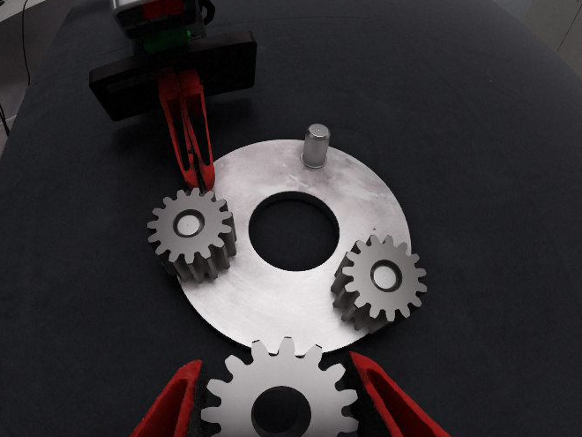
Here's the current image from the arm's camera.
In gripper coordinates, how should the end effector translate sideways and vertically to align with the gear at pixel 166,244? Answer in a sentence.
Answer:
In the tool frame, pointing the fingers straight at the gear at pixel 166,244 calls for a shift of 4.6 cm to the left and 2.8 cm up.
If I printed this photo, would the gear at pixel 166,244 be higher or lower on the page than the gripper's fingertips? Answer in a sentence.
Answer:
The gear at pixel 166,244 is higher in the photo.
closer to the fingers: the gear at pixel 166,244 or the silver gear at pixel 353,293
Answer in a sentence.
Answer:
Measured against the gear at pixel 166,244 and the silver gear at pixel 353,293, the gripper tips sit closer to the silver gear.
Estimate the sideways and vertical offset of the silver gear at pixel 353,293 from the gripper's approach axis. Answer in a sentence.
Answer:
The alignment correction needed for the silver gear at pixel 353,293 in the end effector's frame is 3.7 cm to the right and 1.0 cm up.
